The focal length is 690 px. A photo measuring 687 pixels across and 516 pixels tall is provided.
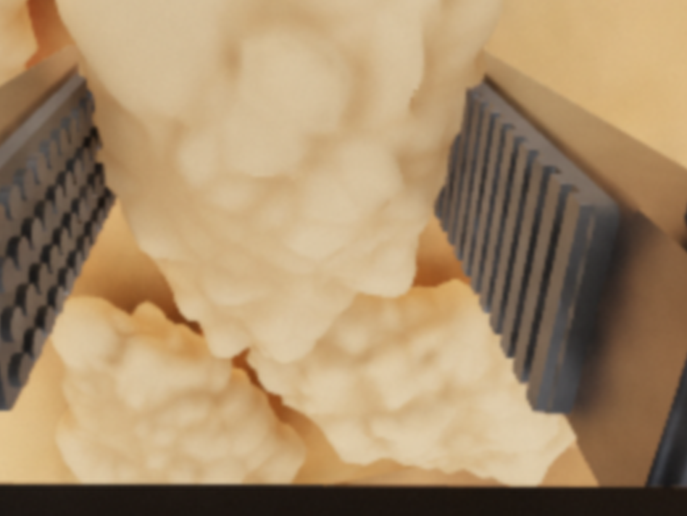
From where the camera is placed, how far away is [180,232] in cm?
9.7

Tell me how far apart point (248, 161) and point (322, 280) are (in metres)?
0.03

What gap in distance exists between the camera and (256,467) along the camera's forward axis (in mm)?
184

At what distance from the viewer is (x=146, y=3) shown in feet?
0.23

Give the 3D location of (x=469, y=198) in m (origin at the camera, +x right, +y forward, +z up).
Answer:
(0.015, 0.089, 0.008)

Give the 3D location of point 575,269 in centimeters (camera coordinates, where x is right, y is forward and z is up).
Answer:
(1.9, 6.1, -0.1)

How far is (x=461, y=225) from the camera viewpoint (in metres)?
0.09

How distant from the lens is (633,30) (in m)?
0.15

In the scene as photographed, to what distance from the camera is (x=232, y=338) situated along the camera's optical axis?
0.12 metres

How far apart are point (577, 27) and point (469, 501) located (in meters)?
0.14

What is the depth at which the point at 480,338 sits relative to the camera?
16.4cm

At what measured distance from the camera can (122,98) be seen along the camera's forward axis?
7.8 centimetres

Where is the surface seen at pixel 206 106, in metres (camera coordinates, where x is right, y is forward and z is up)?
(-0.016, 0.079, 0.018)

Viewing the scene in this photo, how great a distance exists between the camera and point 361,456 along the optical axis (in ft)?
0.60
